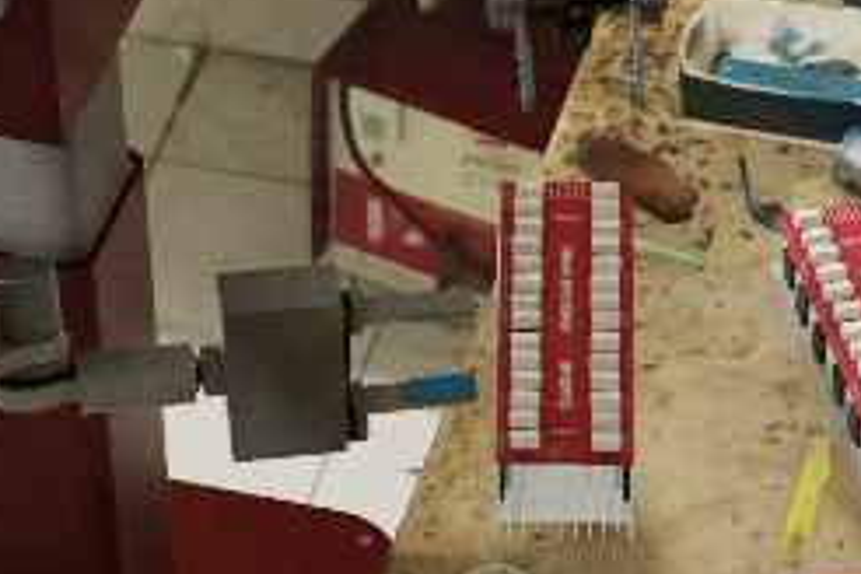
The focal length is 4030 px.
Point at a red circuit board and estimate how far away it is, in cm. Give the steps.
Location: (582, 323)
Edges: (497, 339), (632, 339)
Size in pixels = 632 - 497 = 135 px
Actual size ≈ 9.7 cm
Distance from the camera = focal length * actual size / size in pixels = 4030 * 9.7 / 135 = 289.6 cm
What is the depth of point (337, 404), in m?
2.835
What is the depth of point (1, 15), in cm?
255.1
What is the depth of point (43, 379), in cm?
277.7
